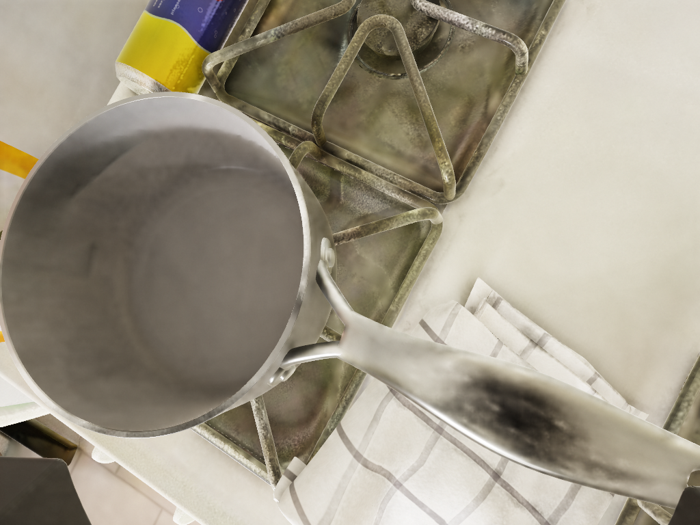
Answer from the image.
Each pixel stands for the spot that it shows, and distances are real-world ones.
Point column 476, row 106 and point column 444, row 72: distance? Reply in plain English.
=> 3.8 cm
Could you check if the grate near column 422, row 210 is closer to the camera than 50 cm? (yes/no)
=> Yes
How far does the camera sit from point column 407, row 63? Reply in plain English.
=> Estimated at 29.3 cm.
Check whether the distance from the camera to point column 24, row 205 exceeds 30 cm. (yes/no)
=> No
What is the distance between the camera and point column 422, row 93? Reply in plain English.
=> Somewhere near 28.8 cm.
